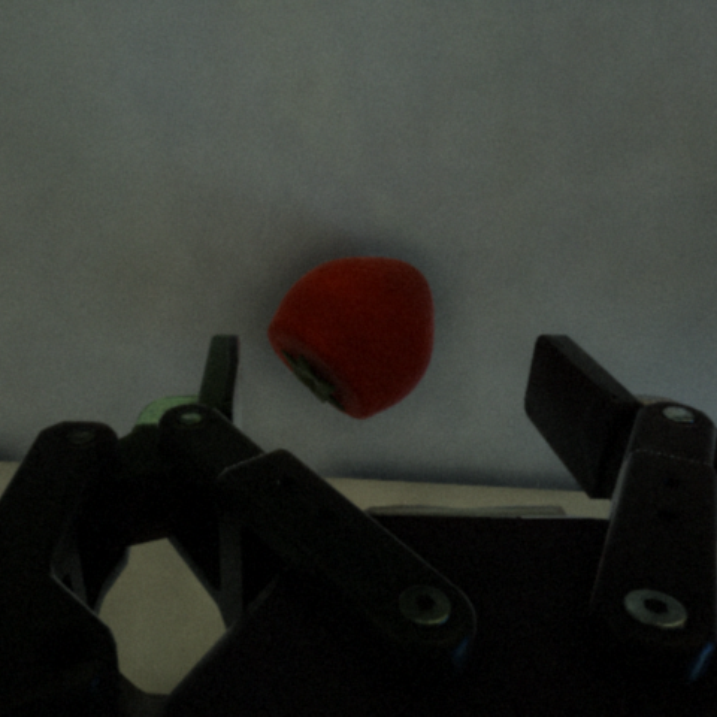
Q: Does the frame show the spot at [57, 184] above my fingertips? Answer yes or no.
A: yes
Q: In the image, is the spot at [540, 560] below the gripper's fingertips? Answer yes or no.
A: yes
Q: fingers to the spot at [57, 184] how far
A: 10.4 centimeters
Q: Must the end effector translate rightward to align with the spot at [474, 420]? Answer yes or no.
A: yes
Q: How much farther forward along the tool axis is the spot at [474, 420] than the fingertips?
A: 4.2 centimeters
